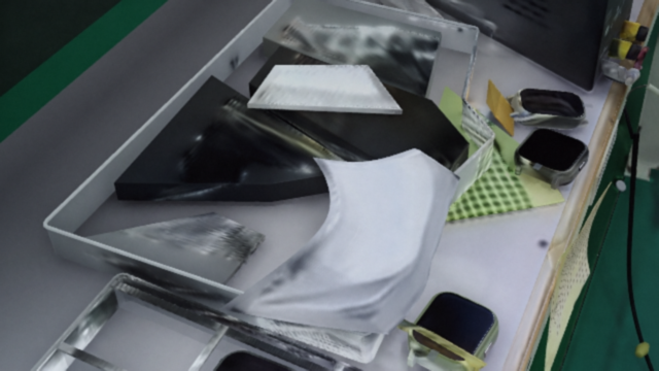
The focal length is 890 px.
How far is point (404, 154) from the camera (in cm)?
59.2
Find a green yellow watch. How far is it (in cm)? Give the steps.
Position in the image: (440, 327)
Edge pixels: (404, 331), (499, 331)
Span in the image = 499 - 404 = 95 px
Actual span ≈ 5.3 cm
Depth = focal length · actual span / span in the image = 890 · 5.3 / 95 = 49.7 cm
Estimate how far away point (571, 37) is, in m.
0.688
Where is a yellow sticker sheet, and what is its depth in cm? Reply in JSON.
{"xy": [579, 272], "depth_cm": 67.2}
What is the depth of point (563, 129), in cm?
66.2
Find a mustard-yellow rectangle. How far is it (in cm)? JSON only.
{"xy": [499, 110], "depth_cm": 67.1}
